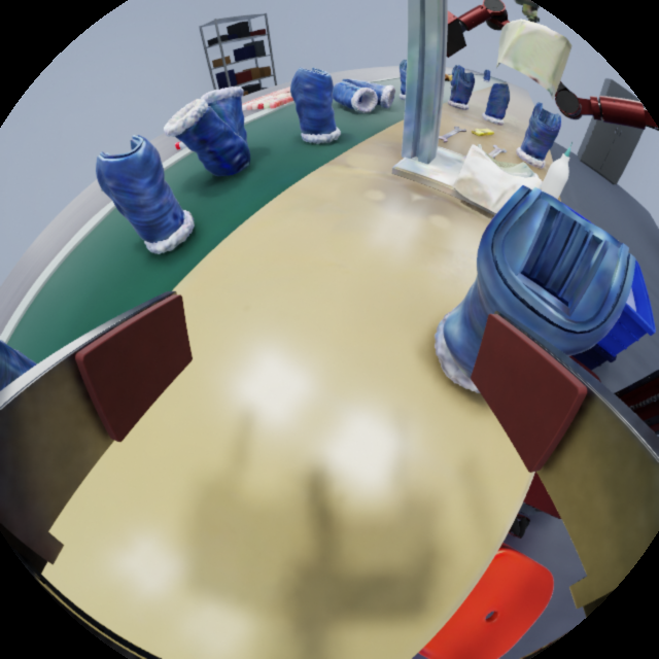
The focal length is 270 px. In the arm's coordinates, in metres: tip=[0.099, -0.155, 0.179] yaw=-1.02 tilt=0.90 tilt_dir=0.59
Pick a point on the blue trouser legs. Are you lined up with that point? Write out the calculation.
Blue trouser legs: pixel (224, 144)
Going straight down, the gripper lands at: (338, 414)
Offset right in the picture ≈ -0.182 m
Offset up in the picture ≈ 0.342 m
Picture right, in the arm's axes = (cos(yaw), sin(yaw)) = (cos(-1.02), sin(-1.02)) = (0.523, -0.852)
Picture up, in the arm's axes = (-sin(yaw), cos(yaw)) = (0.852, 0.523)
Move = offset right × picture right + offset up × picture up = -0.182 × (0.523, -0.852) + 0.342 × (0.852, 0.523) = (0.196, 0.334) m
Target = tip + move = (0.099, -0.155) + (0.196, 0.334) = (0.295, 0.179) m
Length of the move = √(0.196² + 0.334²) = 0.387 m
Lined up (within 0.02 m)? 0.387 ≥ 0.02, so no
